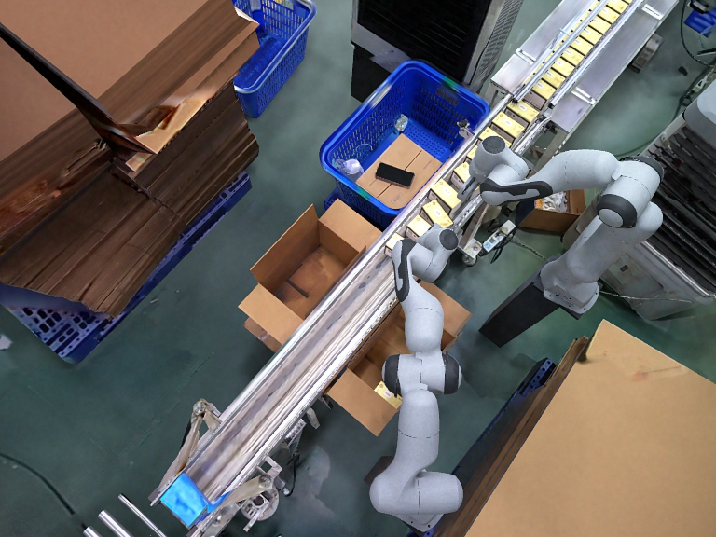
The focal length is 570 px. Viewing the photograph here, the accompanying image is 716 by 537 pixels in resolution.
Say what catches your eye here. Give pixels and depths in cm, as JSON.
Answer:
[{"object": "black phone", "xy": [404, 176], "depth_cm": 250.6}, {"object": "blue block", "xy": [192, 498], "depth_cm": 180.7}, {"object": "metal conveyor roller", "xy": [139, 513], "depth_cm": 218.1}]

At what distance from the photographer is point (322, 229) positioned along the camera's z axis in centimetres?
235.1

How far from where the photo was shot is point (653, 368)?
6.727 feet

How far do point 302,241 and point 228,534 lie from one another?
1.405 meters

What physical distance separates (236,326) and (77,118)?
1.351 metres

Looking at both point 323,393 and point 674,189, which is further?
point 674,189

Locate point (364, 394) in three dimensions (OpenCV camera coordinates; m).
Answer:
(0.025, 0.460, 2.069)

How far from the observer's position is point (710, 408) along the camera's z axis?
2012 millimetres

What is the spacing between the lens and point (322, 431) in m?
2.771

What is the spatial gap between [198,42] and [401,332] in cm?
136.2

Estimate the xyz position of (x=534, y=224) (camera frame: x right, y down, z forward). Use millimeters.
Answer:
(963, -241, 3100)

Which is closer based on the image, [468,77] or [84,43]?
[84,43]

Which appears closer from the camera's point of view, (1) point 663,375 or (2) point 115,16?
(2) point 115,16

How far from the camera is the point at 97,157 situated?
6.679 feet

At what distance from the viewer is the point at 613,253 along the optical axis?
1695mm

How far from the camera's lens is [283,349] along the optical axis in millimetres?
2036

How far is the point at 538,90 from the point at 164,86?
145.2 cm

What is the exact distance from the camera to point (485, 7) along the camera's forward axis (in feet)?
7.275
